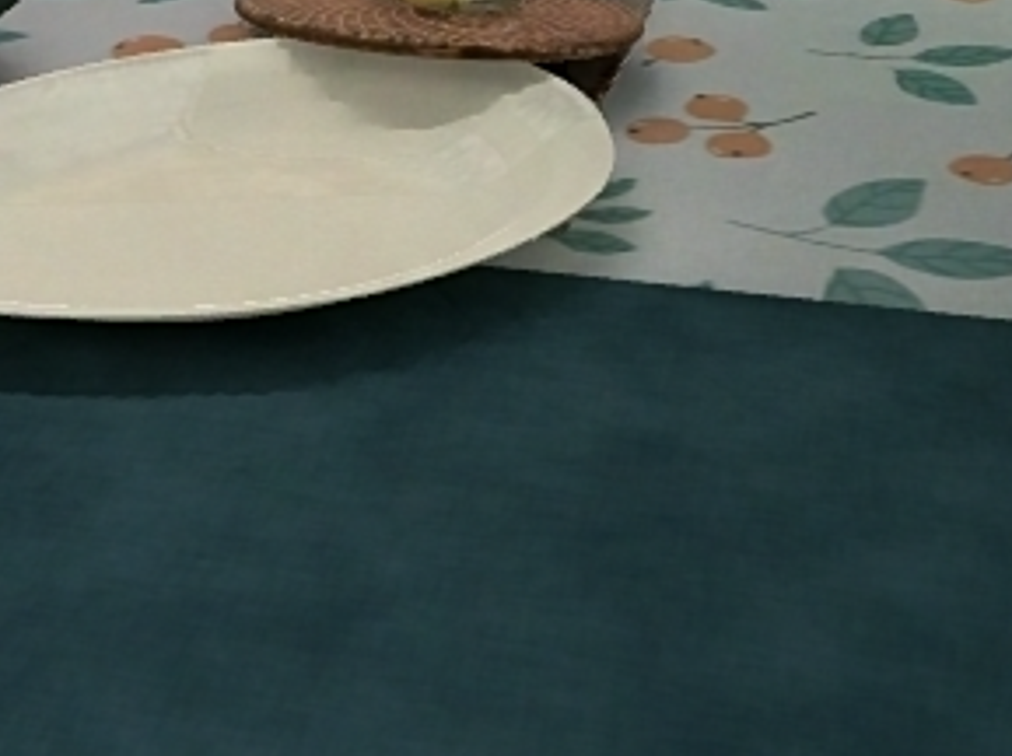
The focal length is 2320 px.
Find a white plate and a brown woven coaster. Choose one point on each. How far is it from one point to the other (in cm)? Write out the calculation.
White plate: pixel (278, 176), depth ≈ 73.9 cm
Brown woven coaster: pixel (506, 40), depth ≈ 75.9 cm
Offset across the image ≈ 8.6 cm
Depth offset = 75.9 - 73.9 = 2.0 cm
Distance = √(offset across the image² + depth offset²) = √(8.6² + 2.0²) = 8.8 cm
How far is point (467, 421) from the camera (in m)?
0.608
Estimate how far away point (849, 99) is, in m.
0.787
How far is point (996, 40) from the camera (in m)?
0.831
